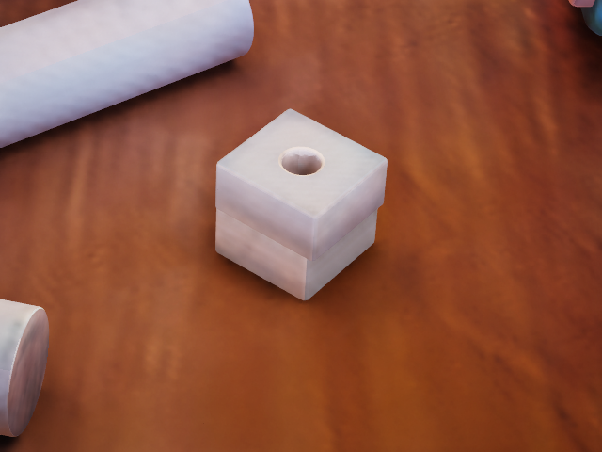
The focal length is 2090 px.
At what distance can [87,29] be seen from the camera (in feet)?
1.806

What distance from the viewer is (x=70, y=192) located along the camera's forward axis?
54.4 centimetres

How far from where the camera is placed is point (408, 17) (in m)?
0.610

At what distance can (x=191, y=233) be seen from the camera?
1.754 feet

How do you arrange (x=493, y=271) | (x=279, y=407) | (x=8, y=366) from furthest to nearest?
(x=493, y=271)
(x=279, y=407)
(x=8, y=366)

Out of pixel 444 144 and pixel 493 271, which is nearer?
pixel 493 271

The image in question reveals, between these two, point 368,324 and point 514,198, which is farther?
point 514,198

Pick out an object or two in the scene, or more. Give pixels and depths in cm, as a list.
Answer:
- wooden square block [324, 172]: 50.8 cm

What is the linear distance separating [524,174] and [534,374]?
0.075 meters

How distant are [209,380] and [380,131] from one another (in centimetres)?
10.6

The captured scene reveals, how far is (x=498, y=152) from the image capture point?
565mm

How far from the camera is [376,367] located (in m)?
0.501

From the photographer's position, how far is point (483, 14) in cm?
61.3

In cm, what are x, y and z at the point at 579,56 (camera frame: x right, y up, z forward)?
(8.0, 4.8, 59.9)

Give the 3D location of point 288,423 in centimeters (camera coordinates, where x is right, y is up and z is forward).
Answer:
(-0.3, -4.6, 48.6)

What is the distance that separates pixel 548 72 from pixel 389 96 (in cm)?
4.7

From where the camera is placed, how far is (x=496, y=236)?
1.768 feet

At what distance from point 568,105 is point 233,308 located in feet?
0.410
